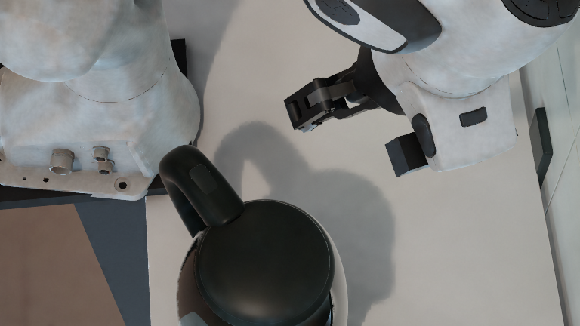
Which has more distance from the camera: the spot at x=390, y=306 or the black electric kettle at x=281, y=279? spot at x=390, y=306
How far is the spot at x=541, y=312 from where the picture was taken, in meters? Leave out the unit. 1.33
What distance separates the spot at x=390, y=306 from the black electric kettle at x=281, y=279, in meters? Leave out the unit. 0.26
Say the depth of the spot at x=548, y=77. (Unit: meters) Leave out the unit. 1.34
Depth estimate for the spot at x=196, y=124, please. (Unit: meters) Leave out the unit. 1.40
